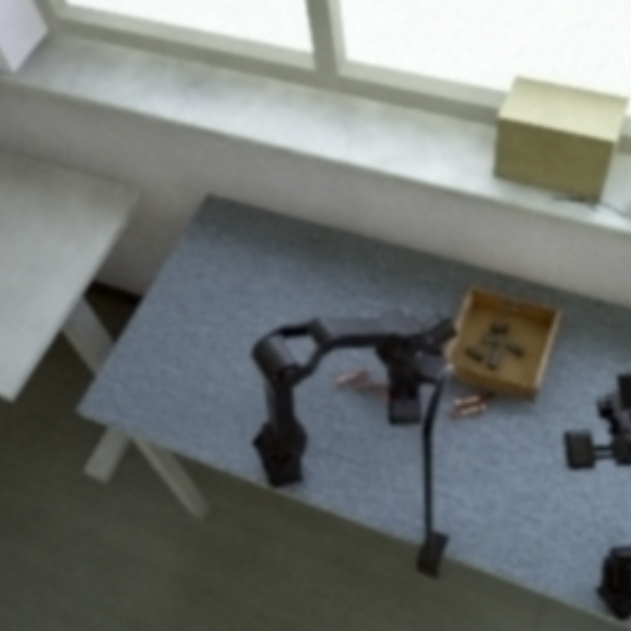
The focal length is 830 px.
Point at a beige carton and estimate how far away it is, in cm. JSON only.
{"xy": [542, 121], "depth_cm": 139.9}
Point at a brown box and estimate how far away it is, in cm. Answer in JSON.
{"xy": [512, 377], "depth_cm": 162.1}
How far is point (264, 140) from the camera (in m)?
1.680
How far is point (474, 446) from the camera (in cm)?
156.2
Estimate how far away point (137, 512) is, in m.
2.375
